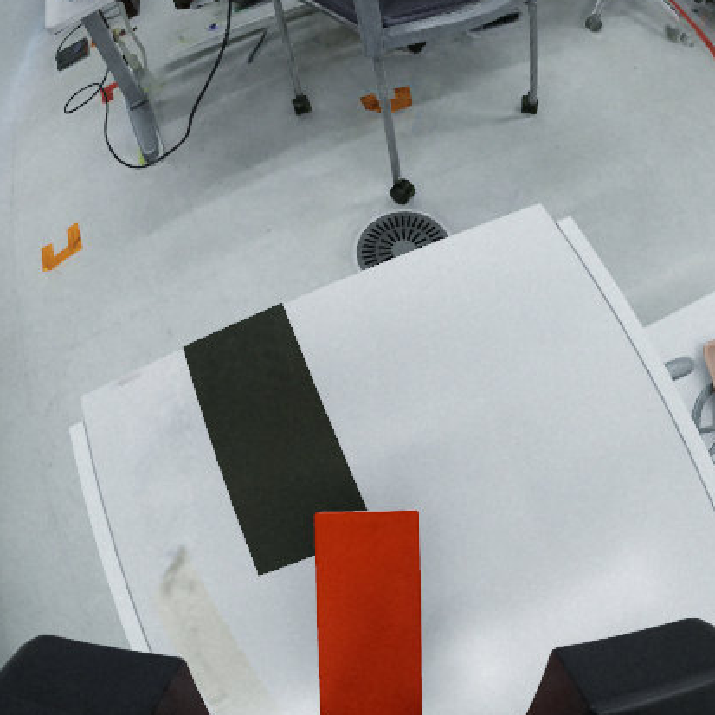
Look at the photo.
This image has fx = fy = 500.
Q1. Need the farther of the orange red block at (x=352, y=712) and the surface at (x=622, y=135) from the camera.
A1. the surface at (x=622, y=135)

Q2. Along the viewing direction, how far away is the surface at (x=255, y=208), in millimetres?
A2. around 1241mm

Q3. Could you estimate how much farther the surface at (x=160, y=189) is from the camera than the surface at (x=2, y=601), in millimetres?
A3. around 356mm

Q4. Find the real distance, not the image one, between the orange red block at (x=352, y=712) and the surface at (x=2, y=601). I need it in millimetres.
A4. around 1342mm

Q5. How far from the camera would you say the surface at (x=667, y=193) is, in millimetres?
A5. around 1148mm

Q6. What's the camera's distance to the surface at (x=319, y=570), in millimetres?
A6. around 129mm

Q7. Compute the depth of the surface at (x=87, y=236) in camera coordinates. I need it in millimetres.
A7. around 1284mm

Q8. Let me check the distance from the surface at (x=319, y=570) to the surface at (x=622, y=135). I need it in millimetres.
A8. around 1525mm

